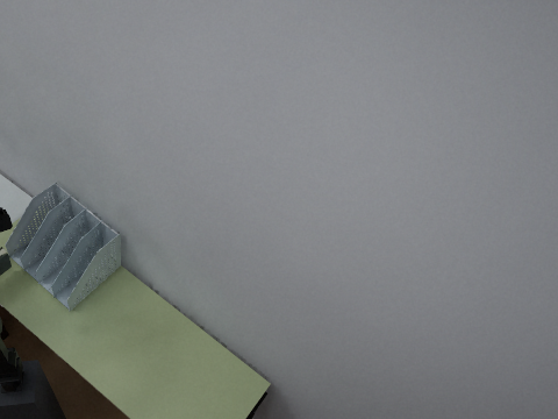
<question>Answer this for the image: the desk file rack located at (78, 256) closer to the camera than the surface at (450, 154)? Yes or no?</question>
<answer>no</answer>
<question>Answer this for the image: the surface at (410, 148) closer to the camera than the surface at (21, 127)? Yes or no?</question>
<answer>yes</answer>
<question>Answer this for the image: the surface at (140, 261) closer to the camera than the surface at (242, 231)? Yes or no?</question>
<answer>no</answer>
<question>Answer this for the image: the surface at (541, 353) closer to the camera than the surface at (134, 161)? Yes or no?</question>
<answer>yes</answer>
